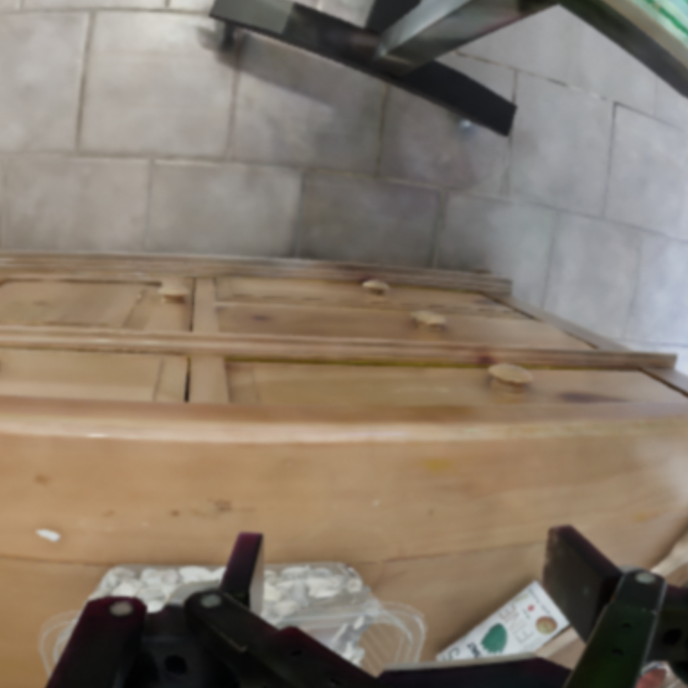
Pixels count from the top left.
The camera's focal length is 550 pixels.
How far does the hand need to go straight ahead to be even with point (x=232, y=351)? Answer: 377 millimeters
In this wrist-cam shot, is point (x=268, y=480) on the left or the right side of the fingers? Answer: left
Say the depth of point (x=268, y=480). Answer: 275 millimeters
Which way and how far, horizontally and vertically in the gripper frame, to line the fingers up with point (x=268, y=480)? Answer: left: 52 millimeters; down: 17 millimeters
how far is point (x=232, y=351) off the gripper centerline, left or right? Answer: left: 111 millimeters
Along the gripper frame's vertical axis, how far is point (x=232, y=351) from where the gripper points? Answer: up: 23 millimeters
